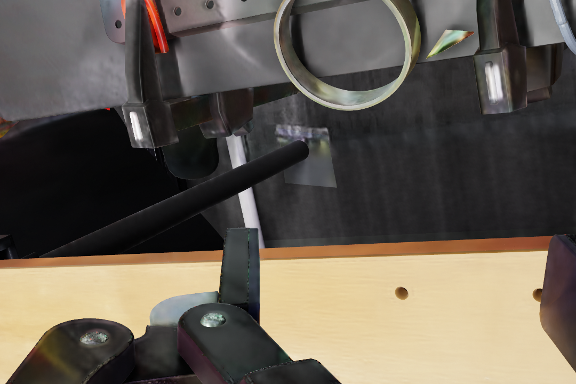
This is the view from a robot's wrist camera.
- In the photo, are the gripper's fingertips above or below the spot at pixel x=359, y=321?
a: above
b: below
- a
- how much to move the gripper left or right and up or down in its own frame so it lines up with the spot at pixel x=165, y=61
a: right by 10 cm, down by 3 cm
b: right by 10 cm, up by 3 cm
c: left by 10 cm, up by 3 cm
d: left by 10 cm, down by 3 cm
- d
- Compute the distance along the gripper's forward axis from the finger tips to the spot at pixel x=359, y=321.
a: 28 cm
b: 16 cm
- a
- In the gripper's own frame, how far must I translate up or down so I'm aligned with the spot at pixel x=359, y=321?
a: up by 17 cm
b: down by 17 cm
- b
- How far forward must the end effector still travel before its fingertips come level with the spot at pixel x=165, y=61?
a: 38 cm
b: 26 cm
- a
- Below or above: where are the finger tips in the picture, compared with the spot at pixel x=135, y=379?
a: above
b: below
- a
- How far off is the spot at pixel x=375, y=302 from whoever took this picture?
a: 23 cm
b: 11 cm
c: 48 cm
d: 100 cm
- c
